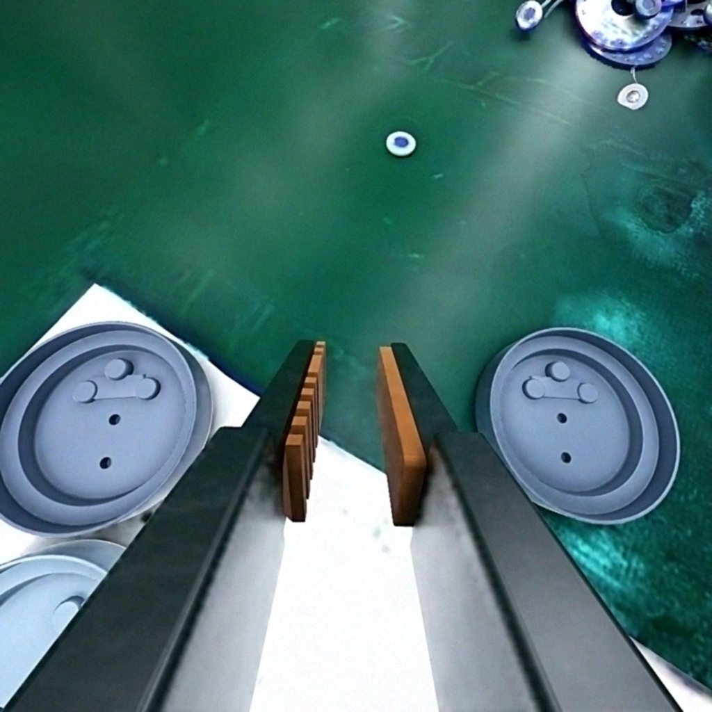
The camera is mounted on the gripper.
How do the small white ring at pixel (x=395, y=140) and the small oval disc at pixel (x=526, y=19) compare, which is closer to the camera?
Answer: the small white ring
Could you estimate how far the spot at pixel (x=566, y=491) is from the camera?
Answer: approx. 9.3 centimeters
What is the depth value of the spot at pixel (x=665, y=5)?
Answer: approx. 15.6 centimeters
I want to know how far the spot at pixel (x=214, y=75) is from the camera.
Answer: approx. 14.8 centimeters
